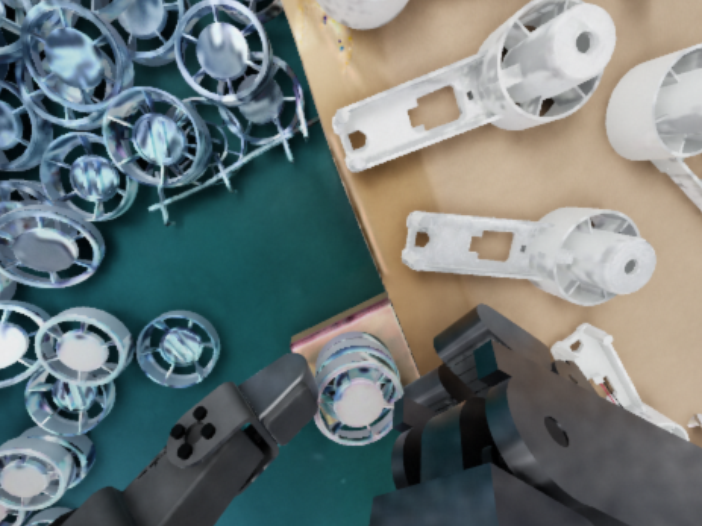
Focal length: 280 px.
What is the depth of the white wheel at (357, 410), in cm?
12.2
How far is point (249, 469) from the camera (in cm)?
9.7
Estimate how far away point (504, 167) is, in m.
0.12
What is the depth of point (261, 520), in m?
0.17
